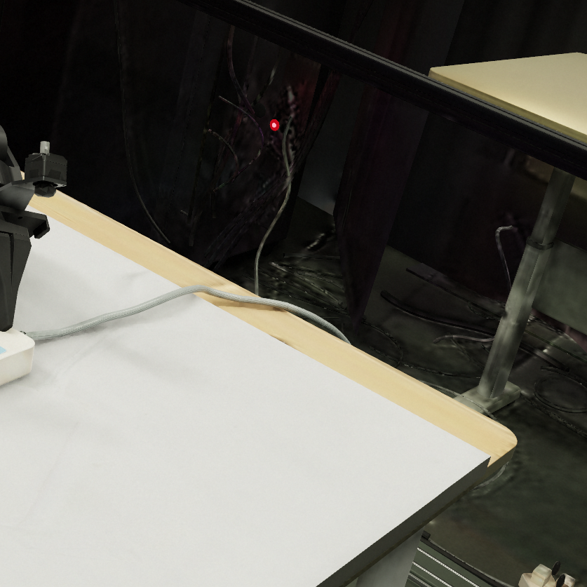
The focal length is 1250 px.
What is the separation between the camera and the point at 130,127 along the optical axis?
8.454ft

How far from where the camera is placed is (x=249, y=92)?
2.624m

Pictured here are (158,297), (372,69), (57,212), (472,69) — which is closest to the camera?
(158,297)

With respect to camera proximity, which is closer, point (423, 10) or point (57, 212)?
point (57, 212)

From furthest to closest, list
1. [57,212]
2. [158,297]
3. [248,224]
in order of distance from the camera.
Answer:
[248,224], [57,212], [158,297]

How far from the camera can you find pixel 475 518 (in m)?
2.207

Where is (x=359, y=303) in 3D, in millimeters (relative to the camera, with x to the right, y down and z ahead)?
(145, 22, 2760)

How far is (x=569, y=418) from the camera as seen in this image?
2646mm

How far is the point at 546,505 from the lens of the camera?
2302mm

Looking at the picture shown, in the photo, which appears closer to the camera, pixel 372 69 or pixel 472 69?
pixel 372 69

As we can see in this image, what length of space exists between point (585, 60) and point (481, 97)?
53.9cm

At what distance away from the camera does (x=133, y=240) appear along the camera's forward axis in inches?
54.47

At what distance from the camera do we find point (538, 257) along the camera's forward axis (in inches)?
95.48

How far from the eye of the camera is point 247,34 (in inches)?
99.52

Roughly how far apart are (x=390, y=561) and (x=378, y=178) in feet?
5.913

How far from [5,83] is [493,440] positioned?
1.793m

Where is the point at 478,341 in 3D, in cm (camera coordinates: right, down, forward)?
(41.7, 10.7, 282.0)

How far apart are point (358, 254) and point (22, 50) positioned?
868 millimetres

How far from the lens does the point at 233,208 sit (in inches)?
108.96

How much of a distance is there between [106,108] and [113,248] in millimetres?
1310

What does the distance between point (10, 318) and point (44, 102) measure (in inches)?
68.14

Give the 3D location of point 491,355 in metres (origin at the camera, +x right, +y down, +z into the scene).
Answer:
(0.399, 0.126, 2.528)

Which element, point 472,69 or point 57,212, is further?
point 472,69
